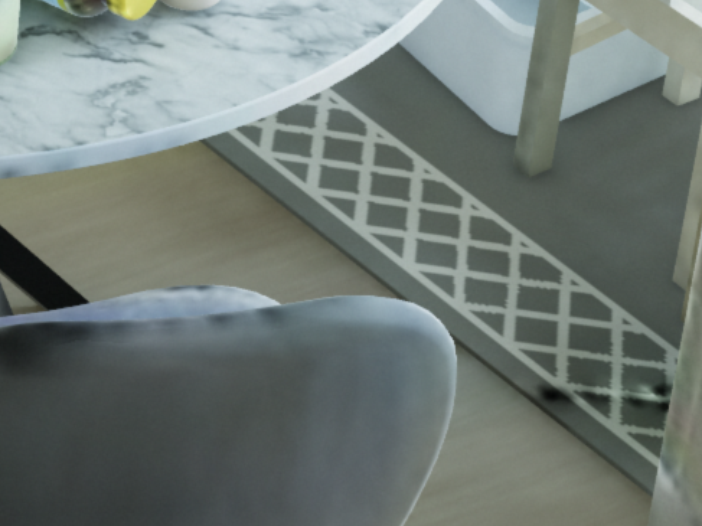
### What's the distance from my viewpoint to pixel (98, 375)?
2.30 m

### What's the distance from my viewpoint to pixel (126, 327)?
2.30 m

### whats closer to the camera pixel (551, 144) or pixel (156, 425)
pixel (156, 425)

### Please report the distance between the lens and pixel (339, 424).
2.42 m

### Is pixel (529, 117) less than 3 m away from where the picture was taken? Return a boolean.
false

